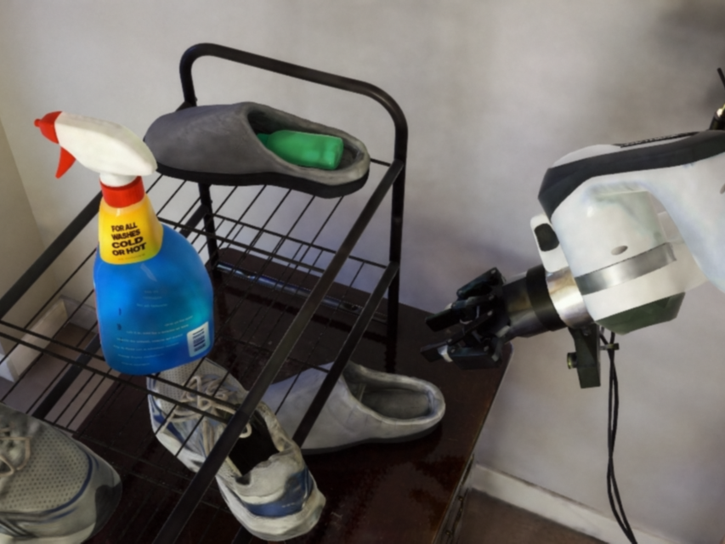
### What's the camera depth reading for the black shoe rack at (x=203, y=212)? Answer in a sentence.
From the lens, the black shoe rack at (x=203, y=212) is about 1.26 m away.

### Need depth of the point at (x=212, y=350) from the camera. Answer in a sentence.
The distance from the camera to the point at (x=212, y=350) is 1.28 m.

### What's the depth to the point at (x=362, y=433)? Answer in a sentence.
Measured from the camera, the point at (x=362, y=433) is 1.15 m away.

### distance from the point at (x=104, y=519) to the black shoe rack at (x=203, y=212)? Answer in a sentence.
The distance separating the point at (x=104, y=519) and the black shoe rack at (x=203, y=212) is roughly 0.60 m.

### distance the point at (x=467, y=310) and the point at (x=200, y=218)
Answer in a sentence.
The Euclidean distance from the point at (x=467, y=310) to the point at (x=200, y=218) measures 0.41 m.

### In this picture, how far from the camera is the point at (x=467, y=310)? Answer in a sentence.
From where the picture was taken, the point at (x=467, y=310) is about 1.07 m away.

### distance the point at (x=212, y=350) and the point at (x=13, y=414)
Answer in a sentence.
Going straight from the point at (x=212, y=350) to the point at (x=13, y=414) covers 0.53 m.

